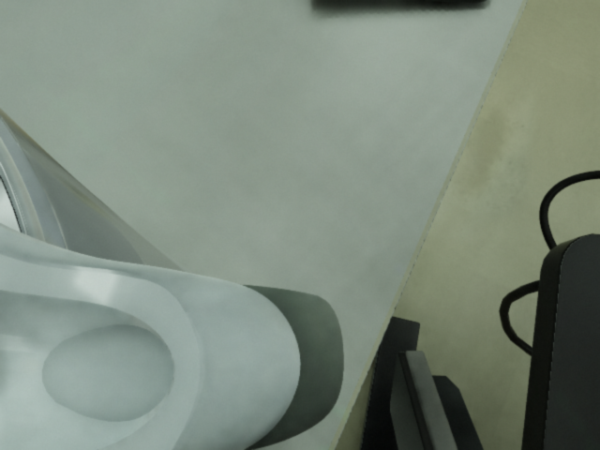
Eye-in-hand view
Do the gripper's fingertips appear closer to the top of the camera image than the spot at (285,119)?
No

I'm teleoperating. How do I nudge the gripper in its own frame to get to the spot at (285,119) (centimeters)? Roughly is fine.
2cm to the left, then 1cm up, then 26cm forward

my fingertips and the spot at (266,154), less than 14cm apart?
No

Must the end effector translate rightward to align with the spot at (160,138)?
No

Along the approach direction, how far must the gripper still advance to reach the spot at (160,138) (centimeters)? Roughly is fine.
25cm

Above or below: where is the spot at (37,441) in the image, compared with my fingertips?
Below

